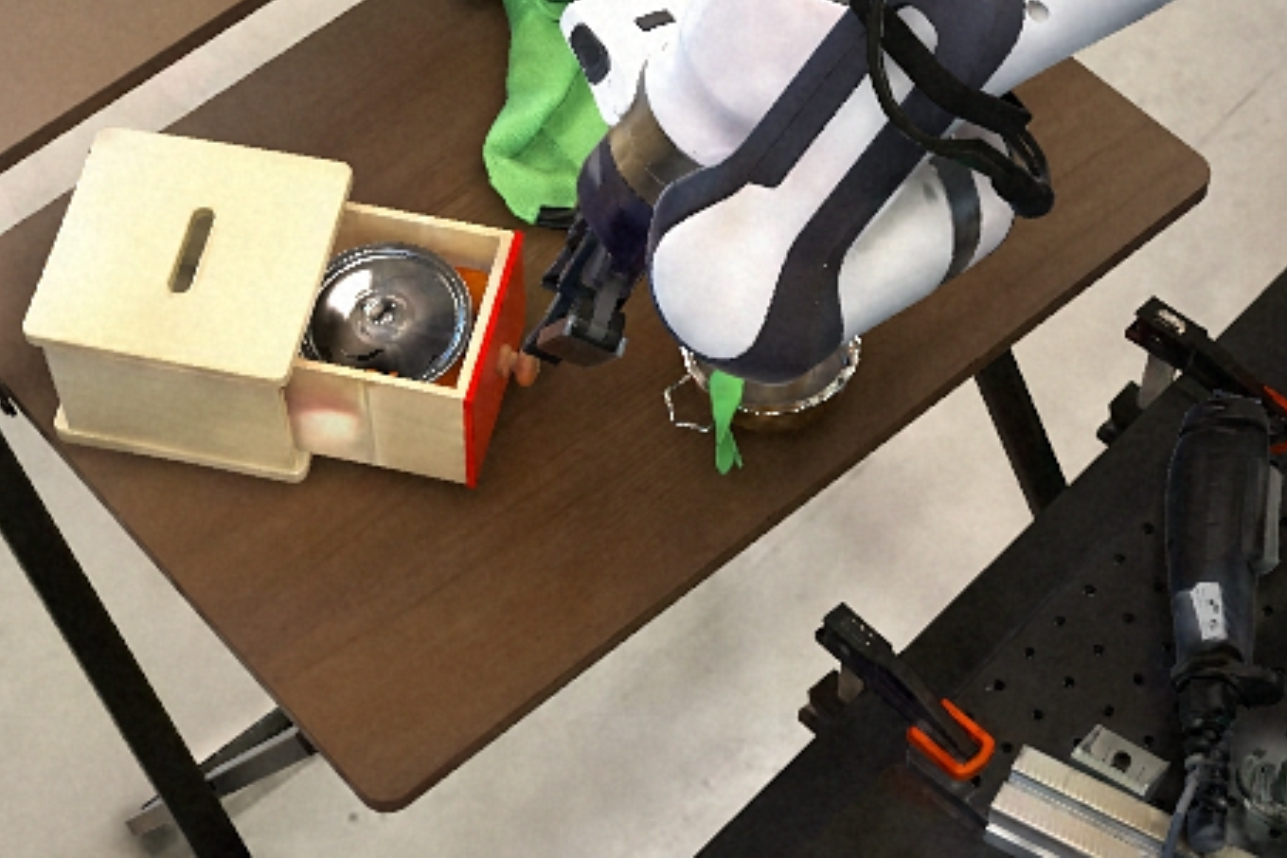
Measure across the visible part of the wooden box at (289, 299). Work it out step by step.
Real span: about 18.0 cm
Edge pixels: (258, 477), (314, 159)
Apparent span = sqrt((314 - 258)^2 + (477 - 159)^2) = 323 px
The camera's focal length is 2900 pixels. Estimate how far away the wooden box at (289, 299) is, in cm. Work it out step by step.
Distance = focal length * real span / apparent span = 2900 * 18.0 / 323 = 161.6 cm
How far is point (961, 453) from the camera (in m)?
2.426
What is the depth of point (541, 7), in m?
1.785
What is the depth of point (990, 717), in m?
1.486
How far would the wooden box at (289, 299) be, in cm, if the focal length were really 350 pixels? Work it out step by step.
Distance = focal length * real span / apparent span = 350 * 18.0 / 323 = 19.5 cm
